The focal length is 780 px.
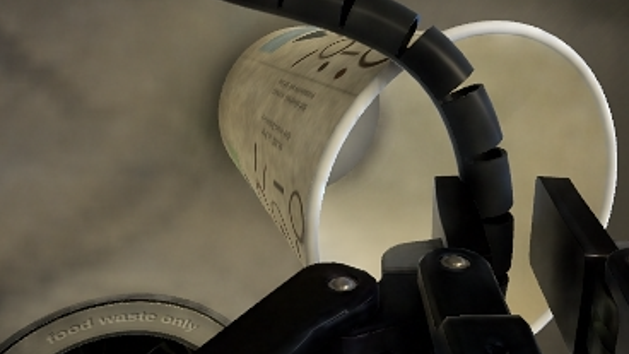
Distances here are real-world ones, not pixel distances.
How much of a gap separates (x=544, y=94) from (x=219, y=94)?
113mm

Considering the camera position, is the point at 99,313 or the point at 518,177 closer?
the point at 518,177

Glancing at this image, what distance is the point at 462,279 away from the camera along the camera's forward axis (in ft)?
0.39

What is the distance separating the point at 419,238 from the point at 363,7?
10.9cm

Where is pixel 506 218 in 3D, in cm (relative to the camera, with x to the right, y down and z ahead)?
(4.2, 0.9, 16.6)

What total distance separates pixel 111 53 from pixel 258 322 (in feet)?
0.53

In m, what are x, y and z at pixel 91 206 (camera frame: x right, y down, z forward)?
(-0.072, 0.009, 0.263)

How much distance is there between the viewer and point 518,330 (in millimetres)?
98

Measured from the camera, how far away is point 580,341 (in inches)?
5.38

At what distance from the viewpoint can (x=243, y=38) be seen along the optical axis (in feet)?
0.87

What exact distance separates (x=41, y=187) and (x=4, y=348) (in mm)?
57

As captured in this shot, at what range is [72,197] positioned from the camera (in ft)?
0.85

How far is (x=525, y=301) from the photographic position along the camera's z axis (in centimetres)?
20.7

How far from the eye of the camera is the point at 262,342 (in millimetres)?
105

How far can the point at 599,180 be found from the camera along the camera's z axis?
20.0cm

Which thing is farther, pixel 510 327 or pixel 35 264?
pixel 35 264

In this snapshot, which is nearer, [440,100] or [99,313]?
[440,100]

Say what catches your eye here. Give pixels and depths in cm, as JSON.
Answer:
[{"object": "black cable wrap", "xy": [457, 110], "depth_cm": 15.3}]
